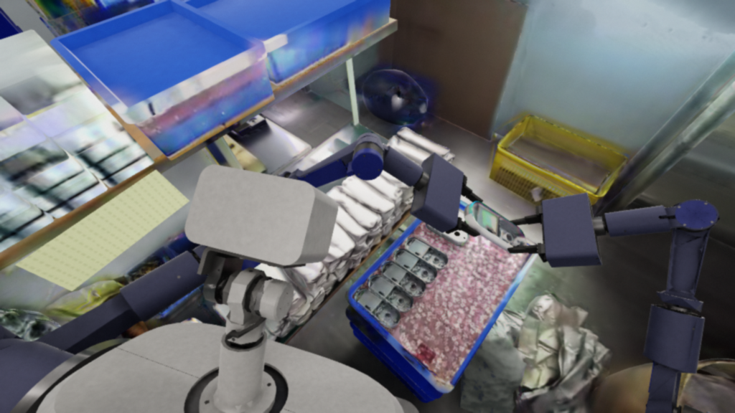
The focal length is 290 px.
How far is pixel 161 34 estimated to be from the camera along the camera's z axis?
0.679m

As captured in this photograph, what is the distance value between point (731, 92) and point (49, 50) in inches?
70.62

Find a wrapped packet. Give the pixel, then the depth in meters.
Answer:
(354, 204), 0.923 meters

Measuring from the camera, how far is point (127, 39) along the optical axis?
26.48 inches

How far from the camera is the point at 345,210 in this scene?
3.044 feet

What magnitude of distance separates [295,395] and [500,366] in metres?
1.247

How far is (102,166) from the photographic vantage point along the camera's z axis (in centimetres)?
51.0

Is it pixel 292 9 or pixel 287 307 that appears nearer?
pixel 287 307

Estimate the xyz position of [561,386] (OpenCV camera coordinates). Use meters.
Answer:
(0.775, 0.721, 1.177)

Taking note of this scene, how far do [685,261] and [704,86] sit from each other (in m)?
1.383

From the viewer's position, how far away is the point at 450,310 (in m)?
1.000

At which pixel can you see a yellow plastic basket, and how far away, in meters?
(507, 163), 1.857 meters

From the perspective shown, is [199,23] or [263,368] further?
[199,23]

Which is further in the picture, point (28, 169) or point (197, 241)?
point (28, 169)

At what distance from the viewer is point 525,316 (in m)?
1.357

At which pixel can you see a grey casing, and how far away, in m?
(497,235), 0.647 m

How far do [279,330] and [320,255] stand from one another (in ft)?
2.035

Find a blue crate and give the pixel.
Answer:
(185,105)

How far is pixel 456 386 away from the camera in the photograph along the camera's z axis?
1370mm

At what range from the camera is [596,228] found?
564 millimetres

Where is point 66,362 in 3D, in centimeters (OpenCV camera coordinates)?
(-31.9, 16.5, 31.2)
